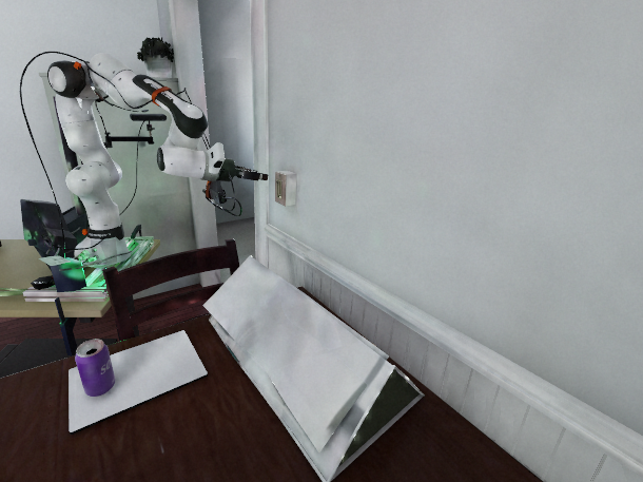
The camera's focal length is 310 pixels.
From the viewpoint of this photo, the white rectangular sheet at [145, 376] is 0.72 m away.
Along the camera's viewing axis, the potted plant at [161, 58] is 1.91 m out.
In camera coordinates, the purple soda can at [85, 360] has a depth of 0.60 m.
